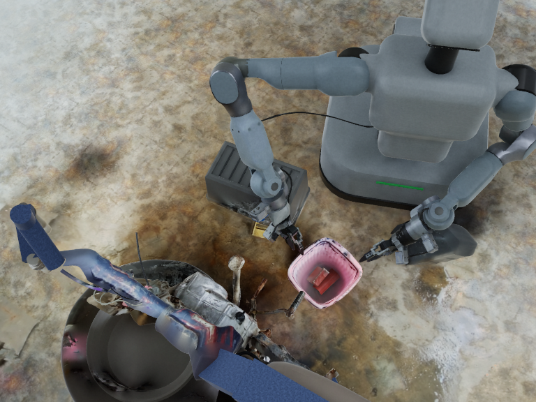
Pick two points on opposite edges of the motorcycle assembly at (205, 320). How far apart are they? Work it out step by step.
Real span ≈ 20.5 cm
Opposite edges: (174, 346), (230, 301)
Span in pixels = √((230 − 174)² + (346 − 301)²) = 72 px
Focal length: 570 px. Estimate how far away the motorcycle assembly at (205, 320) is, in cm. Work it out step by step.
Distance from the camera = focal length × real span / span in pixels = 570 × 20.5 / 72 = 162.3 cm
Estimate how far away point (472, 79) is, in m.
1.423
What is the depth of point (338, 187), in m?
2.079
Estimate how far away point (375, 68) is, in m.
1.480
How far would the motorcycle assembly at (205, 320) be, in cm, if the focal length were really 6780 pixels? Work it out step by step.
Distance from the camera = focal length × real span / span in pixels = 6780 × 20.5 / 72 = 1930.4 cm
